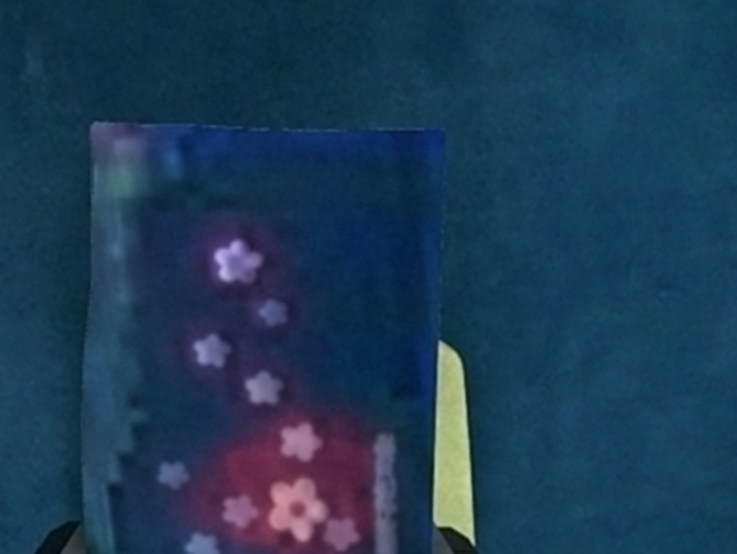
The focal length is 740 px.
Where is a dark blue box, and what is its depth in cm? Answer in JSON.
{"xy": [323, 514], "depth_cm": 11.6}
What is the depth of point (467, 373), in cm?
21.1
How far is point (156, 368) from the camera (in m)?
0.115
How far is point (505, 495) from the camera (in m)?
0.213
